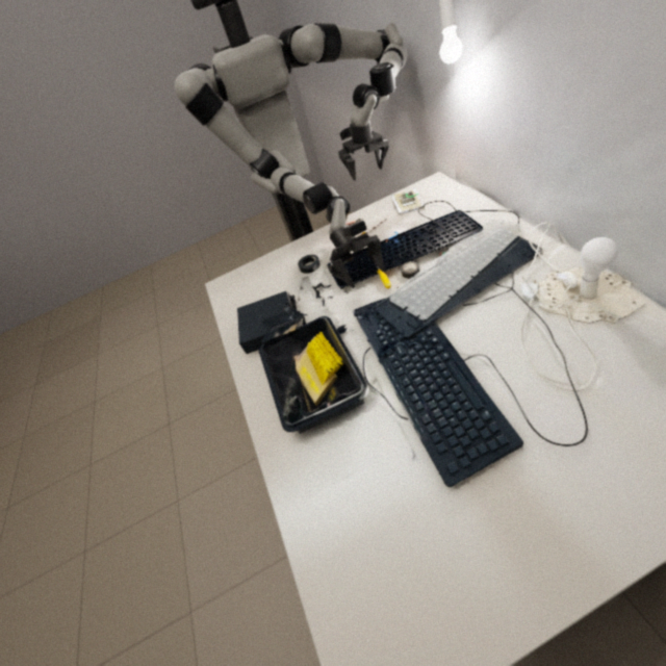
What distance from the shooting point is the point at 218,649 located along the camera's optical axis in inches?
44.71

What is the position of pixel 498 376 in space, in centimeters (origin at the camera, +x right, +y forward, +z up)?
(32.9, 70.4, -8.6)

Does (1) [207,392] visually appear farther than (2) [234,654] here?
Yes

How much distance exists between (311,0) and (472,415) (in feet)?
6.693

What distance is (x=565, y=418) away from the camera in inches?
24.46

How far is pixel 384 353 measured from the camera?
0.779m

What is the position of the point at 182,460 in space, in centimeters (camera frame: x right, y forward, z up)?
(-68.5, 161.9, -58.1)

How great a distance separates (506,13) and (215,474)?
1.749 metres

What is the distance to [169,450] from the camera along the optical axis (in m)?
1.674

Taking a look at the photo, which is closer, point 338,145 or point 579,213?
point 579,213

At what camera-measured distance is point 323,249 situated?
113.2cm

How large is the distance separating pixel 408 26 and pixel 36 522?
243.4cm

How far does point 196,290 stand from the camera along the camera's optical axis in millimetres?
2474

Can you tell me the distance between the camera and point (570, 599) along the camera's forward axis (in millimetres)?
472

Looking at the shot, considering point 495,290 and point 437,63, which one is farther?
point 437,63

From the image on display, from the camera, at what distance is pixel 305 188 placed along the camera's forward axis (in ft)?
3.051

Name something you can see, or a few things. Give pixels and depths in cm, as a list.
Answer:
- black keyboard shell [420,240]: 102.0 cm
- black box [253,329]: 90.0 cm
- black tray [280,370]: 79.2 cm
- translucent keyboard membrane [428,301]: 84.5 cm

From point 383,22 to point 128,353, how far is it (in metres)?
2.120
